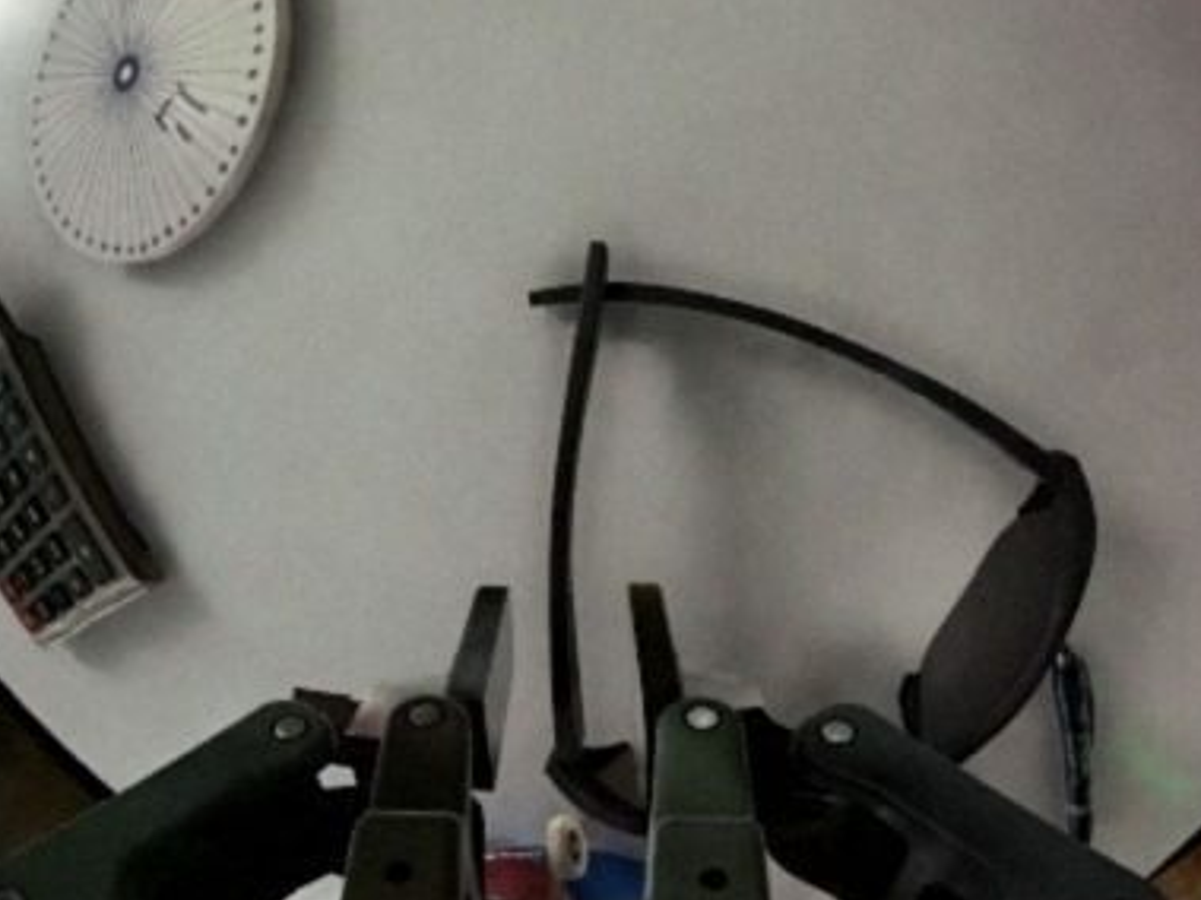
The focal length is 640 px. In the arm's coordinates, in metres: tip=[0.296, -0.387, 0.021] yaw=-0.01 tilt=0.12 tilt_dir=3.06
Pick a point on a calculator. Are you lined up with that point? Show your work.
Calculator: pixel (26, 499)
Where the gripper would land: (573, 603)
Gap right in the image: about -0.188 m
Gap up in the image: about 0.003 m
Image right, in the arm's axes = (cos(yaw), sin(yaw)) = (cos(-0.01), sin(-0.01)) = (1.000, -0.010)
Image up, in the arm's axes = (-sin(yaw), cos(yaw)) = (0.010, 1.000)
Move = gap right * image right + gap up * image up = -0.188 * (1.000, -0.010) + 0.003 * (0.010, 1.000) = (-0.188, 0.005) m
New position = tip + move = (0.296, -0.387) + (-0.188, 0.005) = (0.108, -0.382) m
Length of the move = sqrt((-0.188)^2 + 0.005^2) = 0.188 m
Lined up (within 0.02 m)? 0.188 >= 0.02, so no
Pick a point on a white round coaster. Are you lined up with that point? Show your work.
White round coaster: pixel (134, 131)
Where the gripper would land: (573, 603)
Gap right in the image: about -0.119 m
Gap up in the image: about 0.113 m
Image right, in the arm's axes = (cos(yaw), sin(yaw)) = (cos(-0.01), sin(-0.01)) = (1.000, -0.010)
Image up, in the arm's axes = (-sin(yaw), cos(yaw)) = (0.010, 1.000)
Move = gap right * image right + gap up * image up = -0.119 * (1.000, -0.010) + 0.113 * (0.010, 1.000) = (-0.118, 0.114) m
New position = tip + move = (0.296, -0.387) + (-0.118, 0.114) = (0.178, -0.273) m
Length of the move = sqrt((-0.118)^2 + 0.114^2) = 0.164 m
Lined up (within 0.02 m)? 0.164 >= 0.02, so no
